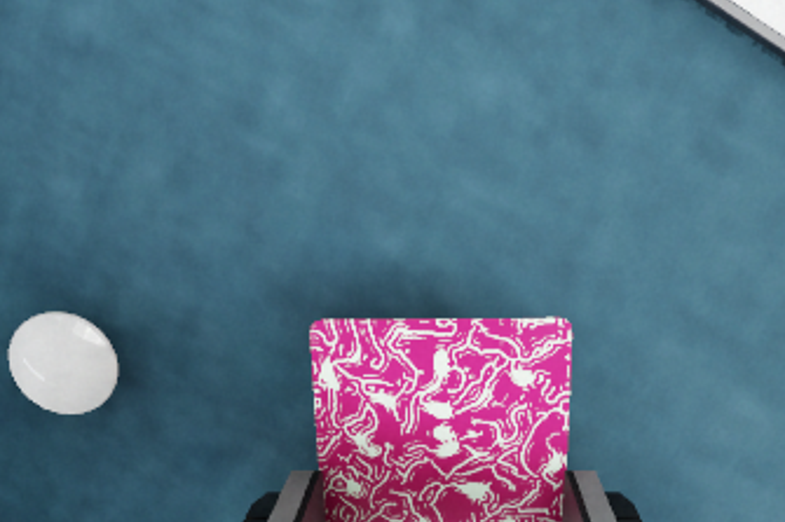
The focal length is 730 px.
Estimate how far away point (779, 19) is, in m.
0.17
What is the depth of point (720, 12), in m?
0.17
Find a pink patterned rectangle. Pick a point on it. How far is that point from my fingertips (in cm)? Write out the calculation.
Where the fingertips would meet: pixel (443, 513), depth ≈ 16.6 cm
Pink patterned rectangle: pixel (427, 408), depth ≈ 16.0 cm
Ahead = object depth − fingertip depth = 16.0 − 16.6 = -0.6 cm
Right of the fingertips ≈ -0.3 cm
Down from the fingertips ≈ -2.5 cm
Total distance = √(ahead² + right² + down²) = √((-0.6)² + (-0.3)² + (-2.5)²) = 2.6 cm
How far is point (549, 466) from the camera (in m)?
0.17
